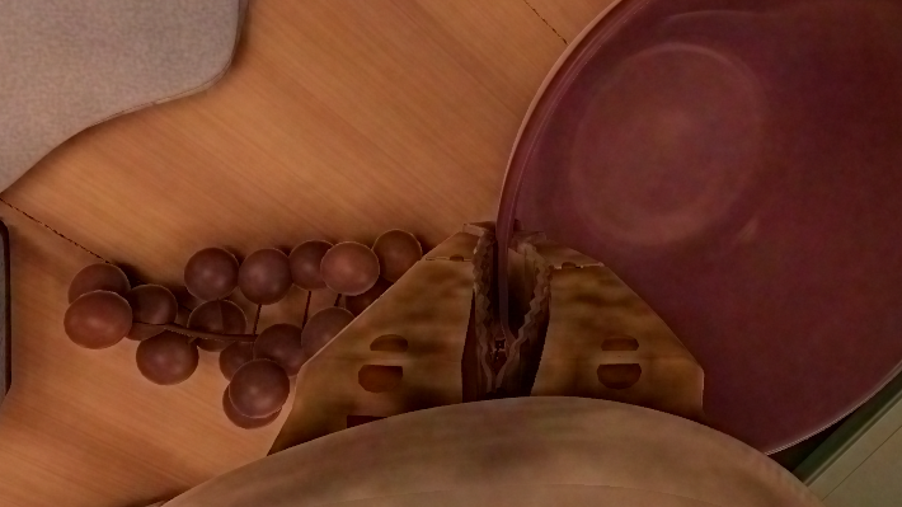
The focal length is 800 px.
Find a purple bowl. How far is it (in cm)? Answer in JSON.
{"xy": [789, 206], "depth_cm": 28.6}
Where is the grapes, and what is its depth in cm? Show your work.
Position in the image: (273, 357)
Edges: (240, 265), (256, 429)
Size in pixels = √((256 − 240)² + (429 − 265)²) = 165 px
Real size ≈ 5.0 cm
Depth = focal length × real size / size in pixels = 800 × 5.0 / 165 = 24.2 cm
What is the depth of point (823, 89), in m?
0.265
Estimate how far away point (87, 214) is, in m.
0.248
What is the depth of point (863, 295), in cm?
26.6
